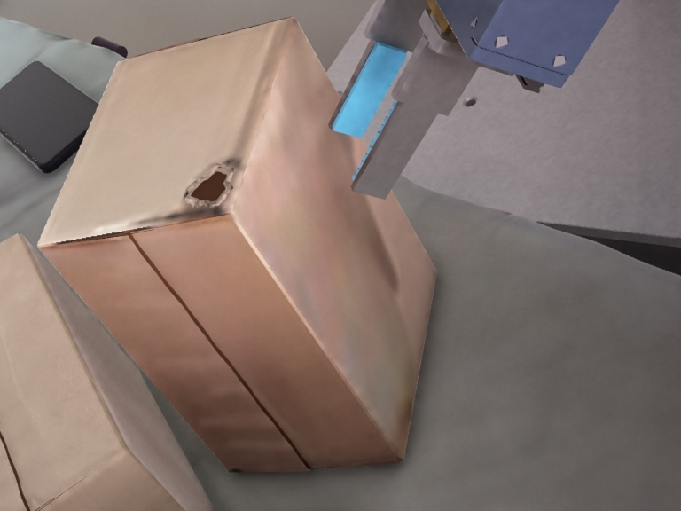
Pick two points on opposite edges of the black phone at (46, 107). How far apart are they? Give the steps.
Actual size ≈ 7.9 cm
Endpoints: (13, 145), (70, 82)
Apparent size = √((70 − 13)² + (145 − 82)²) = 85 px
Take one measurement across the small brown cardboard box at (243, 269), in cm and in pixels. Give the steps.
Actual size ≈ 25.7 cm
Endpoints: (125, 58), (353, 466)
Apparent size = √((353 − 125)² + (466 − 58)²) = 467 px
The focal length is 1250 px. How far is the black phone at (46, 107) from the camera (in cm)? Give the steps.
Distance from the camera = focal length × actual size ÷ apparent size = 1250 × 7.9 ÷ 85 = 116.2 cm
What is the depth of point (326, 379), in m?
0.641
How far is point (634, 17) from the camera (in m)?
1.010
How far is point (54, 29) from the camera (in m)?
2.395
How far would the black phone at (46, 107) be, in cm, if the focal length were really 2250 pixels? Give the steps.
Distance from the camera = focal length × actual size ÷ apparent size = 2250 × 7.9 ÷ 85 = 209.1 cm
